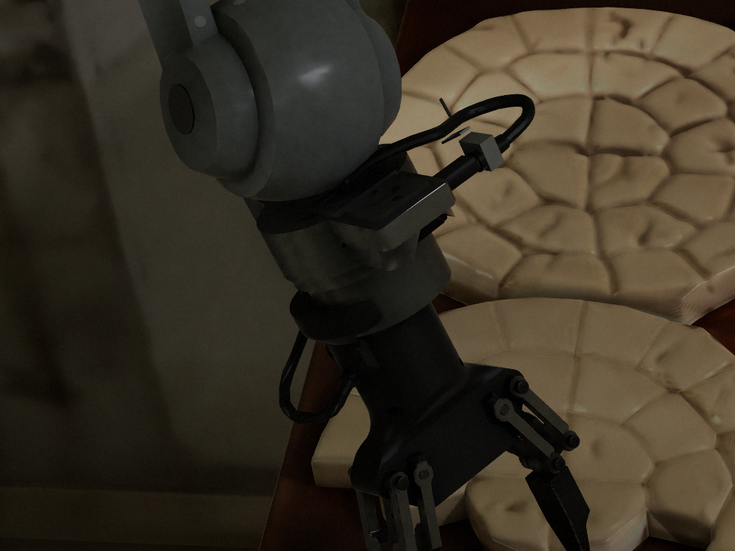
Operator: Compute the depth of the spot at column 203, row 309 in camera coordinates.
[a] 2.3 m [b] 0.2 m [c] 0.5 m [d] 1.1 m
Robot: a
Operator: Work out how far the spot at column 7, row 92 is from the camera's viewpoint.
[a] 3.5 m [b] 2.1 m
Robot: b
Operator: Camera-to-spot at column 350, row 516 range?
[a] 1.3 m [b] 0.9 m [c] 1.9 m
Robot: a
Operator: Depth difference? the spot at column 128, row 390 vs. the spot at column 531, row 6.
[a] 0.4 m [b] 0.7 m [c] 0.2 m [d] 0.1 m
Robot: b
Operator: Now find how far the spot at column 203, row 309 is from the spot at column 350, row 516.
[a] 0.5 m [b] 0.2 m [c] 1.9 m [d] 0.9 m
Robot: d
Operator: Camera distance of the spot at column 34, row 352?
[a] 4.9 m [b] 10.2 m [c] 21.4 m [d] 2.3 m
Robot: d
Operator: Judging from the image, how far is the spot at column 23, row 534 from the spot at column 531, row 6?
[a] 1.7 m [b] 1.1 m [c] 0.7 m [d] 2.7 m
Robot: b
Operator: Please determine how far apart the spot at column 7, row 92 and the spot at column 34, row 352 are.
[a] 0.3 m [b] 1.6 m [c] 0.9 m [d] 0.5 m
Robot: a
